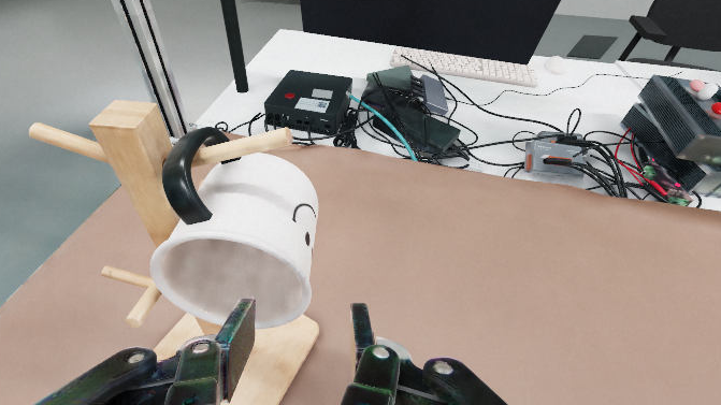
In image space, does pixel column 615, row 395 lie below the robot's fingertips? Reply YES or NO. YES
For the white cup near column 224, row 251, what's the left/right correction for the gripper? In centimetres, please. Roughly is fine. 7cm to the left
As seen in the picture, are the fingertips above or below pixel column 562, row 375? above
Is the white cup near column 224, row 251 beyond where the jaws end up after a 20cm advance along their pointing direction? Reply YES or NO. NO
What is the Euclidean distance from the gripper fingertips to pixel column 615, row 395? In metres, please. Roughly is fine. about 0.45m
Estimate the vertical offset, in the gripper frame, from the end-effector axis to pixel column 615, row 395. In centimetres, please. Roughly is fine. 20cm down
